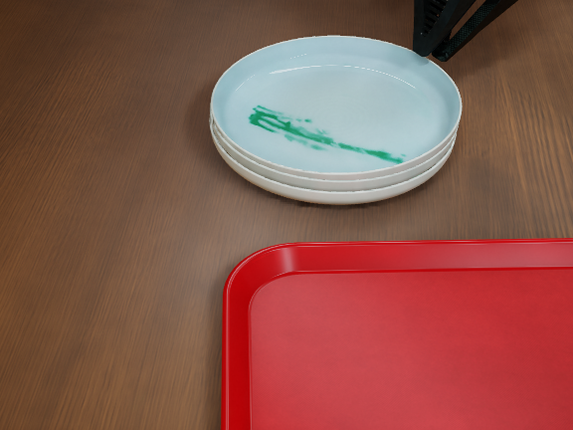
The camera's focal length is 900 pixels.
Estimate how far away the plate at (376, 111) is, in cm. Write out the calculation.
Physical size ≈ 18.6 cm
Edge pixels: (210, 107), (461, 107)
Apparent size = 461 - 210 = 251 px
Distance = focal length · physical size / apparent size = 900 · 18.6 / 251 = 66.7 cm
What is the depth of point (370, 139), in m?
0.654
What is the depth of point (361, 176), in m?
0.597
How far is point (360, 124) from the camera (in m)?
0.669
